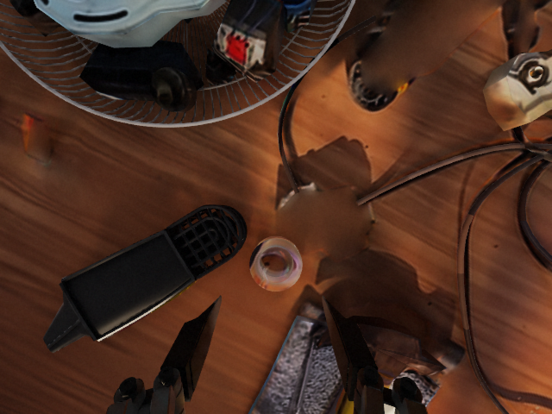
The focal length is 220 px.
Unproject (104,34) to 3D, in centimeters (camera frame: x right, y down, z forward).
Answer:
(-11.0, -11.1, 14.4)

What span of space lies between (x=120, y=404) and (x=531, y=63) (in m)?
0.370

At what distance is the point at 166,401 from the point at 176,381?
1.4cm

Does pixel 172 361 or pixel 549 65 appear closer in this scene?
pixel 172 361

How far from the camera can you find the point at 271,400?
0.217m

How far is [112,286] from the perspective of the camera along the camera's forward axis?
191 millimetres

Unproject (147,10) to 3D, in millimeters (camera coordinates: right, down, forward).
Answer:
(-82, -126, 144)

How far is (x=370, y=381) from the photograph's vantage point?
0.088 m

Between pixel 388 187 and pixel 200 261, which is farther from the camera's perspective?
pixel 388 187

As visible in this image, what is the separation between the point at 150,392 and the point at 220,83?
23.7cm

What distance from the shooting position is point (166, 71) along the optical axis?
0.618 ft

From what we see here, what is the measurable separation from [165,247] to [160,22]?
0.167m

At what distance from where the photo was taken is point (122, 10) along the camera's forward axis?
0.468 feet

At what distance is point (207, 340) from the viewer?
0.411ft

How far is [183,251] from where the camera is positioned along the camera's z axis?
19.5 centimetres

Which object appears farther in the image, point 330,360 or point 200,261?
point 330,360

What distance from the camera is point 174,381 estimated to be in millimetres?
89
